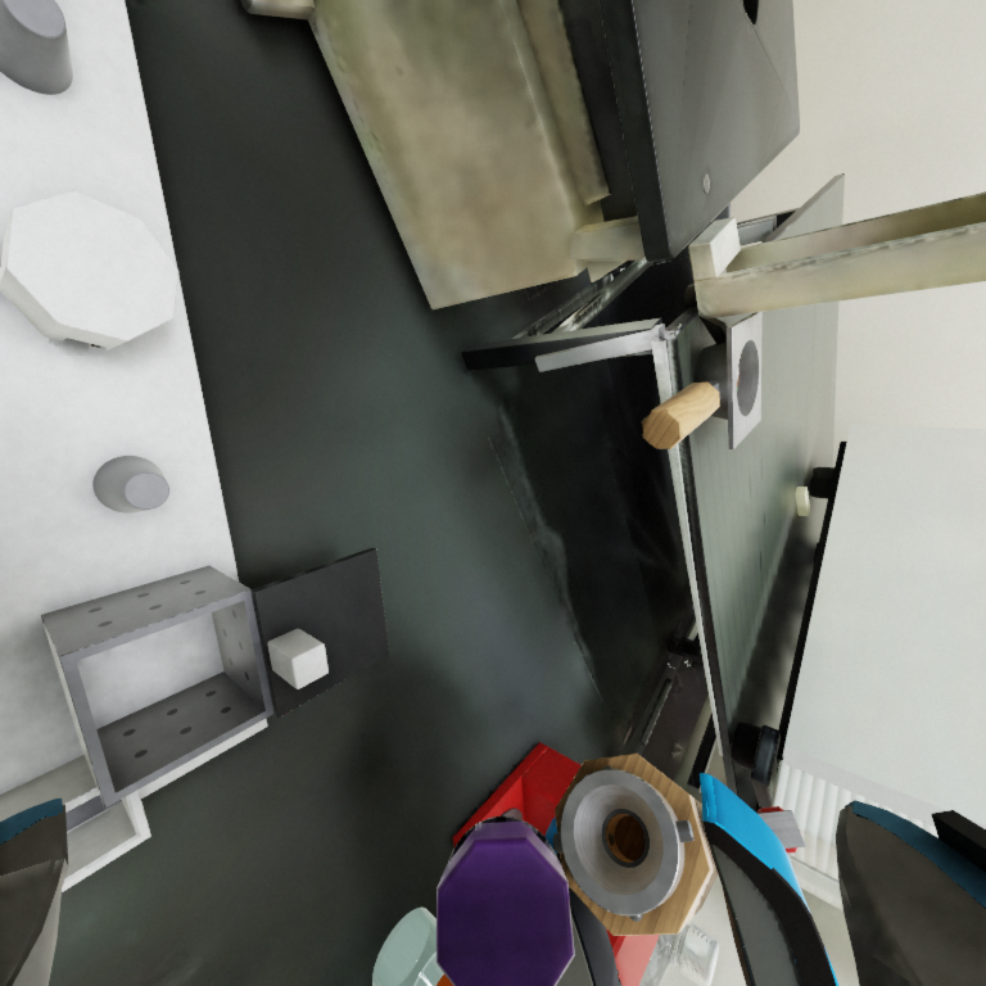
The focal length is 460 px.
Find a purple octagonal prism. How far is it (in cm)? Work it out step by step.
Location: (488, 931)
Opposite edges: (436, 901), (569, 901)
Apparent span = 569 - 436 = 133 px
Actual span ~ 2.2 cm
Depth = focal length * actual span / apparent span = 460 * 2.2 / 133 = 7.6 cm
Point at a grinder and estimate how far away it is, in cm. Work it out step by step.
Location: (614, 850)
Opposite edges: (563, 796), (702, 905)
Apparent span = sqrt((702 - 563)**2 + (905 - 796)**2) = 177 px
Actual span ~ 5.4 cm
Depth = focal length * actual span / apparent span = 460 * 5.4 / 177 = 14.0 cm
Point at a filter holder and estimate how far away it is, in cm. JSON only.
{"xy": [684, 414], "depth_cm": 20.2}
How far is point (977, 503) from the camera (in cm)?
42.1
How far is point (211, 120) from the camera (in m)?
0.205
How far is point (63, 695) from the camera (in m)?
0.181
